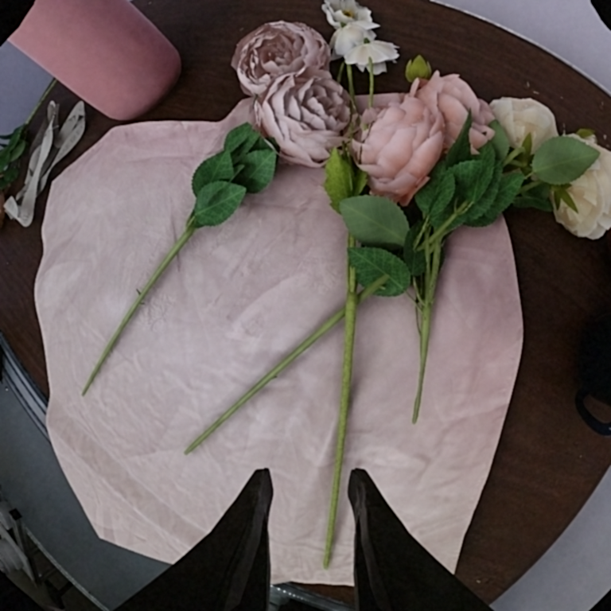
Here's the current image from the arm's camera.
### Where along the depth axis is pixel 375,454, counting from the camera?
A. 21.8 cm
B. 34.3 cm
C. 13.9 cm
A

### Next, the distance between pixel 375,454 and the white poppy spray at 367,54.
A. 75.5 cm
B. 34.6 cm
B

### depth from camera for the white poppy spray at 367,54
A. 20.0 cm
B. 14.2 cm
A

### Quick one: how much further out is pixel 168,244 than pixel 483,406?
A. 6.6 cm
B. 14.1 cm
A

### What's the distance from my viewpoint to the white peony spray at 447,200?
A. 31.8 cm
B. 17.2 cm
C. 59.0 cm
B

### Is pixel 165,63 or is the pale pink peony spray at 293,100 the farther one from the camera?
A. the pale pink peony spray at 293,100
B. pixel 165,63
B

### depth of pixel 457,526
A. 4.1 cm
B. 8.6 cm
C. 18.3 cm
C

